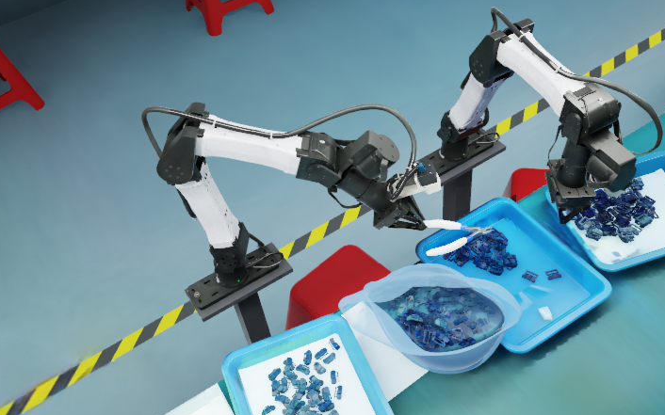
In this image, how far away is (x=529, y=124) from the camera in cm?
279.6

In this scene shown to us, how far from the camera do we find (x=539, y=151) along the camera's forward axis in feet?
8.816

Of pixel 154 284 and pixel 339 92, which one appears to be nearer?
pixel 154 284

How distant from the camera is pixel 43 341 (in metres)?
2.318

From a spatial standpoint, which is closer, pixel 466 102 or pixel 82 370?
pixel 466 102

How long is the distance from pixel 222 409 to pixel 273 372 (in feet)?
0.388

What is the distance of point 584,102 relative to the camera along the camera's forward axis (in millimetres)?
1131

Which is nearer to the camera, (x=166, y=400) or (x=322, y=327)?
(x=322, y=327)

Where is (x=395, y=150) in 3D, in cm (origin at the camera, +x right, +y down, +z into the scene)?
(10.9, -10.0, 118.5)

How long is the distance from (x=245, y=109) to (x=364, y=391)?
201.4cm

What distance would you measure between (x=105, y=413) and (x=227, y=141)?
1328mm

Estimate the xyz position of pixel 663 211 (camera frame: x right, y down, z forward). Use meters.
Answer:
(0.723, 0.008, 1.488)

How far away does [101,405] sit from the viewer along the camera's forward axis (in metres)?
2.129

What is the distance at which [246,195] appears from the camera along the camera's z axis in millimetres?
2694

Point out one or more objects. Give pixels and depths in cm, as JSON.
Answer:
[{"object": "translucent container", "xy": [378, 301], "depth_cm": 126.7}, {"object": "white liner", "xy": [364, 413], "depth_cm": 124.2}, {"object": "blue tray", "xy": [359, 359], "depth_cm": 128.4}, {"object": "white handled cutting pliers", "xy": [443, 248], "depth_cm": 124.5}]

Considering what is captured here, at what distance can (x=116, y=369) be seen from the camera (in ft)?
7.256

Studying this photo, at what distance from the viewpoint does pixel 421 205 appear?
2.557 metres

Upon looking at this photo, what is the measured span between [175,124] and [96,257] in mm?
1515
